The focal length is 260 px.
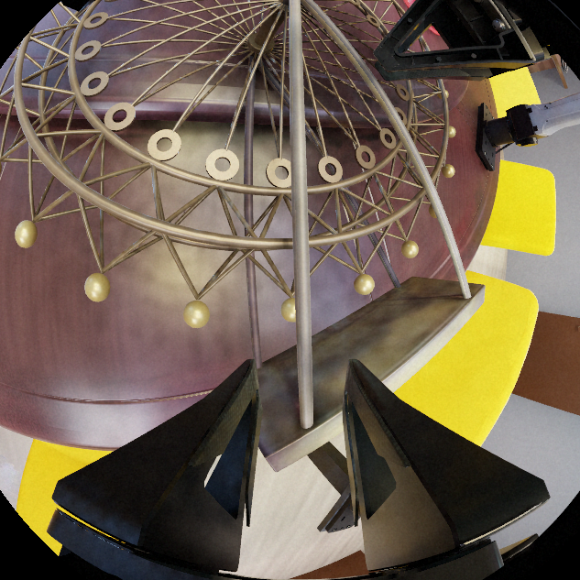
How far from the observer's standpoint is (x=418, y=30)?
8.5cm

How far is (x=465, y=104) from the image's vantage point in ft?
1.189

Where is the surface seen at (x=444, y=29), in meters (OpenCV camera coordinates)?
(0.096, -0.166, 0.078)

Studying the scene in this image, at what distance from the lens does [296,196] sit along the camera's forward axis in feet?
0.321

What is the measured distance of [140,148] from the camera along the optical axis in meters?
0.172

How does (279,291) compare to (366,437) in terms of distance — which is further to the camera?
(279,291)

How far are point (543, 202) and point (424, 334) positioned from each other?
0.798 meters

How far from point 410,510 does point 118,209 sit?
0.126 m

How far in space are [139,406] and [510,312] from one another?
59.4 centimetres

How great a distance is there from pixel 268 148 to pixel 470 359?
44.8 centimetres

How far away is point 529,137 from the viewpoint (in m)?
0.285

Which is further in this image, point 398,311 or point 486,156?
point 486,156

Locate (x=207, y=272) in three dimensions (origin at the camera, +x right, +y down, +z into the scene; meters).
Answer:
(-0.071, -0.015, 0.214)

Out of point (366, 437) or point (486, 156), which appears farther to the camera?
point (486, 156)

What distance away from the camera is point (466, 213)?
373mm

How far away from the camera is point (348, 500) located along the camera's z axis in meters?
0.323

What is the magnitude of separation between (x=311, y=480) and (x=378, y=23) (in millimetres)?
1884

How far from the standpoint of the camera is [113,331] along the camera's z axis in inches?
7.24

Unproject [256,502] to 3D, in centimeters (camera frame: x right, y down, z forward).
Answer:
(-22.6, 128.1, 116.5)

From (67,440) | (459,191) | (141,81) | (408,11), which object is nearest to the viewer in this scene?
(408,11)

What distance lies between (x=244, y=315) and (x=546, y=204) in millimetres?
880

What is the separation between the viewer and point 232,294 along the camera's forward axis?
225 millimetres

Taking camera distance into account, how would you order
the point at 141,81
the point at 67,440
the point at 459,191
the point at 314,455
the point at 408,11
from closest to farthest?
the point at 408,11 → the point at 141,81 → the point at 67,440 → the point at 459,191 → the point at 314,455
